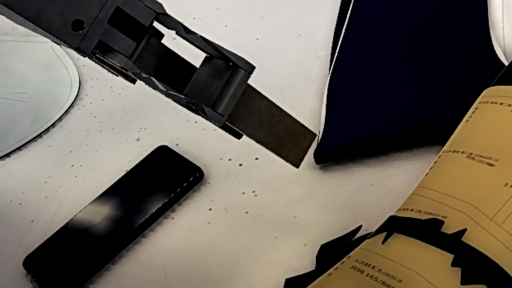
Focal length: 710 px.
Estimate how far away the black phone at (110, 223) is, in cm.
57.3
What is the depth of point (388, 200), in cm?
52.2
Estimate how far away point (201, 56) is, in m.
0.781
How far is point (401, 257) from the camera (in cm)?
39.6
